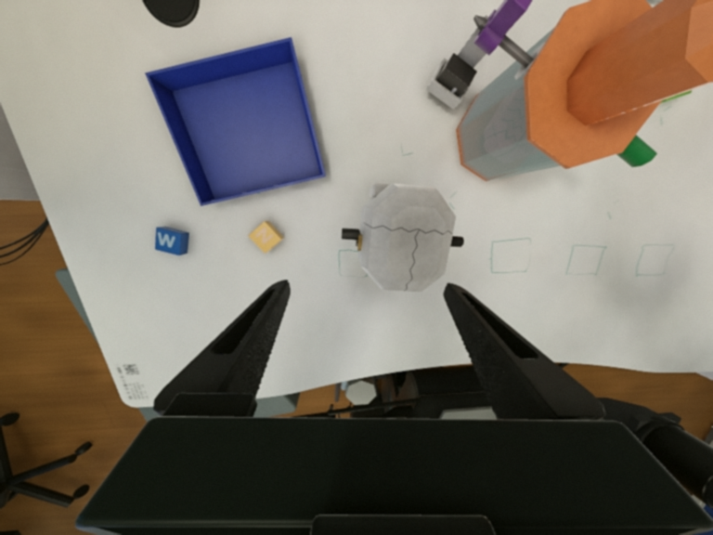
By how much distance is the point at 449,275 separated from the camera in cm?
30.5

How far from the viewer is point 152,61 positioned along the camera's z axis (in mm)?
221

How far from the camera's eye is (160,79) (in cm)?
21.1

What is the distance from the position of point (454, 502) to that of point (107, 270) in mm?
429

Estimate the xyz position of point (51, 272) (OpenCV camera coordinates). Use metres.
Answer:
(-1.328, 0.022, 0.901)

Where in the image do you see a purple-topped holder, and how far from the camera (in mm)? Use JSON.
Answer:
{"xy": [489, 44], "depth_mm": 157}

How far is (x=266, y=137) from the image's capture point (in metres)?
0.24

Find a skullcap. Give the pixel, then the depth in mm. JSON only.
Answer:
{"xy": [410, 228], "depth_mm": 167}

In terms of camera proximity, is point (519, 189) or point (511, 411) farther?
point (519, 189)

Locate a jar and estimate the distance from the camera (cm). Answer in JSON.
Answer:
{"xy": [499, 140], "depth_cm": 19.5}

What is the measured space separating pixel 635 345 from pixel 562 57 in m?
0.49

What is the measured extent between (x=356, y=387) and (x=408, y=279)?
1.892 ft

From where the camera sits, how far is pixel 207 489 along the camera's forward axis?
3.6 cm

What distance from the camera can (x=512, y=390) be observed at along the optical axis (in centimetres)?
7.1

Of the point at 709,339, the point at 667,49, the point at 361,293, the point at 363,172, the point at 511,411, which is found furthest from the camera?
the point at 709,339

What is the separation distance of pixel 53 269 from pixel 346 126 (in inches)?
57.84

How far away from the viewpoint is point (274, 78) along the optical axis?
22.8cm

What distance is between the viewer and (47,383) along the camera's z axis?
1047 millimetres

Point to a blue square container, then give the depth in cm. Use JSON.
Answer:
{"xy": [218, 144], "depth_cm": 24.2}

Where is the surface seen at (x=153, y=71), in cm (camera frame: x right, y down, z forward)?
(-20.0, -19.3, 20.4)

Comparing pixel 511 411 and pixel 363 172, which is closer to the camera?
pixel 511 411
